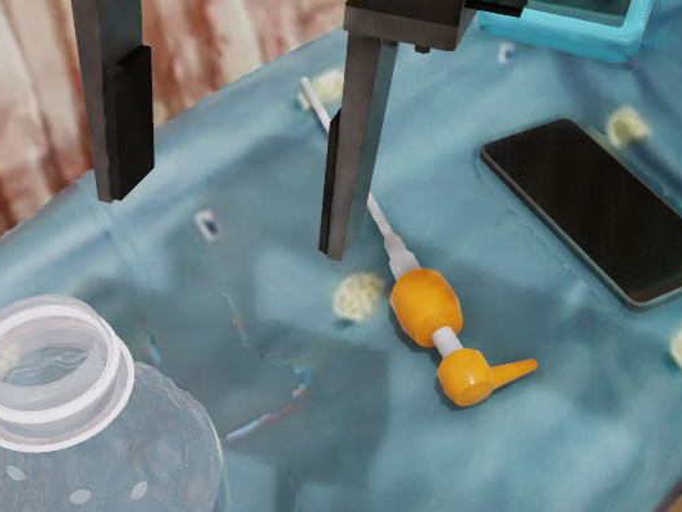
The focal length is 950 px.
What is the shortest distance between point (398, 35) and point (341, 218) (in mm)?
59

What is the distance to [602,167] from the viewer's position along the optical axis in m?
0.64

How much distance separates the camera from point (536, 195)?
2.017ft

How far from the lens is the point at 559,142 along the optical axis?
2.144 feet

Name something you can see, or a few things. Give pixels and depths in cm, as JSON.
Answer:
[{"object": "black smartphone", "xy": [616, 251], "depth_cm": 58.0}]

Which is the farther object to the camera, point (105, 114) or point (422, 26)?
point (105, 114)

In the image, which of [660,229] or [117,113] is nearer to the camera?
[117,113]

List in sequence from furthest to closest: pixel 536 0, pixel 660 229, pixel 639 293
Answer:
1. pixel 536 0
2. pixel 660 229
3. pixel 639 293

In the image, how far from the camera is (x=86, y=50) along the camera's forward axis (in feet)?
0.84

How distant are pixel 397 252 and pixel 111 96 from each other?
311 mm

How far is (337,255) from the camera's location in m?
0.27

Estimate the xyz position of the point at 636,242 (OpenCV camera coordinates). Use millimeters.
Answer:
(181, -8, 585)

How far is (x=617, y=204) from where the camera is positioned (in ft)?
2.00

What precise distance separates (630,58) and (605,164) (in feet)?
0.47

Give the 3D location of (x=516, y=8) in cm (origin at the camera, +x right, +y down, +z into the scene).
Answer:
(3.9, -5.6, 21.4)

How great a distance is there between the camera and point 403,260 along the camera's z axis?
54.9 cm

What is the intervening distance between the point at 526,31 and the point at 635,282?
26.8 cm

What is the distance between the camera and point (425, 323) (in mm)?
511
